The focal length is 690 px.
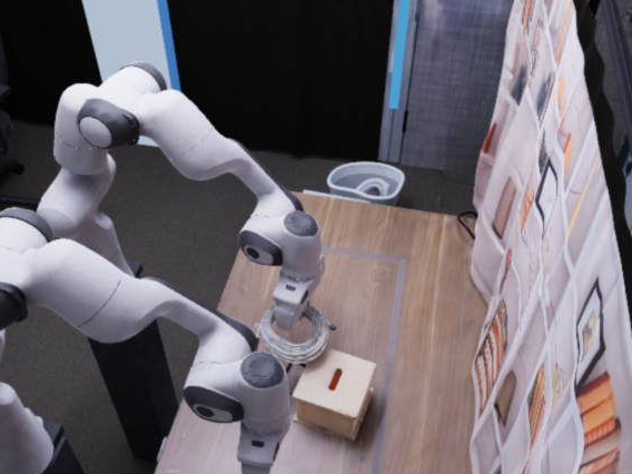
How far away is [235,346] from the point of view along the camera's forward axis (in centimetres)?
120.0

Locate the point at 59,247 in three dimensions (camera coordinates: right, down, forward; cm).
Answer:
(-37.4, 1.6, 101.3)

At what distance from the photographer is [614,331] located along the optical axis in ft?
2.373

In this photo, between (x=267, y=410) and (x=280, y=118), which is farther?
(x=280, y=118)

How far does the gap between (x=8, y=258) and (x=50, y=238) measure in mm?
98

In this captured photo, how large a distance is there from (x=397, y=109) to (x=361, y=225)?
144.7cm

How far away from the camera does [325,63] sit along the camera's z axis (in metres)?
3.193

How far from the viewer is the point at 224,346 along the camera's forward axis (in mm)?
1192

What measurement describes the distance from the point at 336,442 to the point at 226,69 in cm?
219.5

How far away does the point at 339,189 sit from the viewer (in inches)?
116.99

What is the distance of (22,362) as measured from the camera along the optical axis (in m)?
2.723

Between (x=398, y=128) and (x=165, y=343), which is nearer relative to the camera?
(x=165, y=343)

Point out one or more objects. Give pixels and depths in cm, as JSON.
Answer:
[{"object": "container", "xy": [357, 184], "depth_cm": 316.3}, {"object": "white ethernet cable", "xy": [316, 316], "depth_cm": 160.1}, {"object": "wooden box", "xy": [314, 392], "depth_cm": 151.8}]

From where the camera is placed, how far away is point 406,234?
6.617 feet

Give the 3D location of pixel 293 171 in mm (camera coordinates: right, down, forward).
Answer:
(-116, -332, 3540)

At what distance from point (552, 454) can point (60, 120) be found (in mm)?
1100

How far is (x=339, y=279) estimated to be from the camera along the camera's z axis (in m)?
1.892

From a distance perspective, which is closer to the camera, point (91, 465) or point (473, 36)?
point (91, 465)
